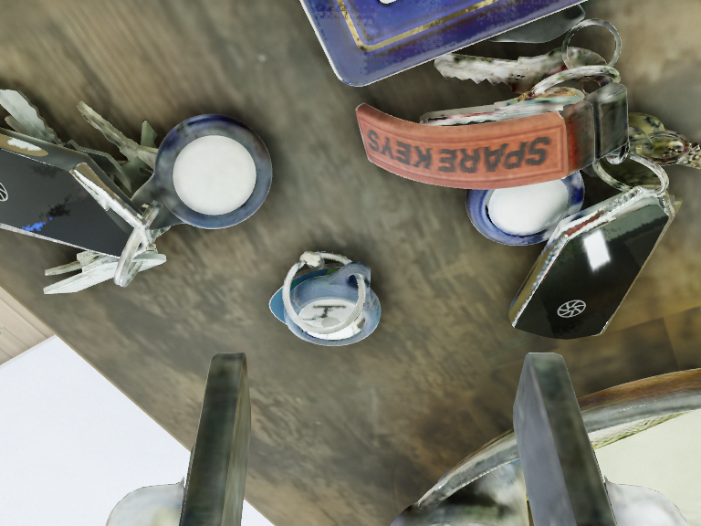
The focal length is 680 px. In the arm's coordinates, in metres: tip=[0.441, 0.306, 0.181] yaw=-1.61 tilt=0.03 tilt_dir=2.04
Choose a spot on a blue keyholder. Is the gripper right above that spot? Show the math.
Blue keyholder: at (335, 305)
Where the gripper would land: (382, 138)
Gap right in the image: about -0.015 m
Gap up in the image: about -0.072 m
Image right, in the arm's axes = (cos(yaw), sin(yaw)) = (cos(-1.61), sin(-1.61)) = (-0.039, -0.999)
Image up, in the arm's axes = (-sin(yaw), cos(yaw)) = (0.999, -0.039)
Move = gap right * image right + gap up * image up = -0.015 * (-0.039, -0.999) + (-0.072) * (0.999, -0.039) = (-0.071, 0.018) m
Goal = tip + move = (0.441, 0.306) + (-0.071, 0.018) = (0.370, 0.324) m
Length of the move = sqrt((-0.071)^2 + 0.018^2) = 0.073 m
Lined up (within 0.02 m)? 0.073 >= 0.02, so no
